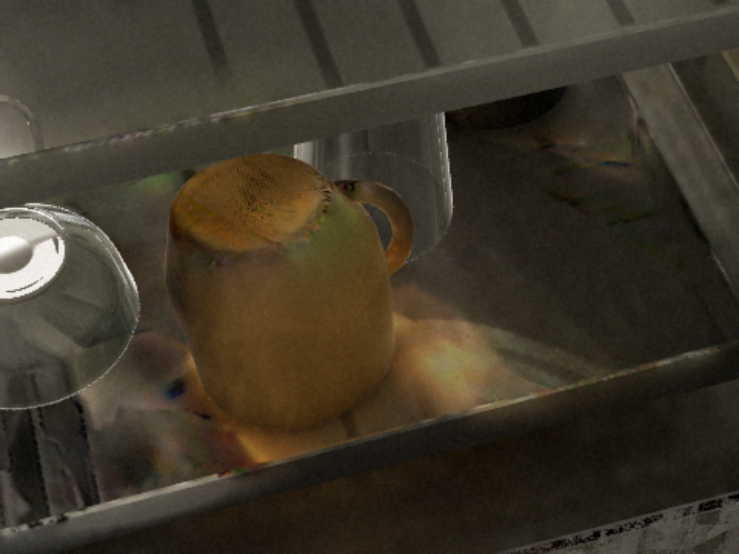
Operator: Estimate depth: the glass bowl seen at [53, 336].
[A] 116.0 cm
[B] 69.8 cm
[C] 192.9 cm
[D] 320.7 cm
Robot: B
Operator: From where this photo was taken, how far away is point [473, 222]?
[A] 142.6 cm
[B] 77.0 cm
Robot: B
Operator: distance the glass bowl seen at [53, 336] and the orange-brown mug seen at [239, 234]
[A] 39.0 cm
[B] 19.3 cm
[C] 9.5 cm
Robot: C
Operator: Find the distance between point [533, 0] and the camera.
[A] 26.8 cm
[B] 57.2 cm
[C] 122.0 cm
Robot: B
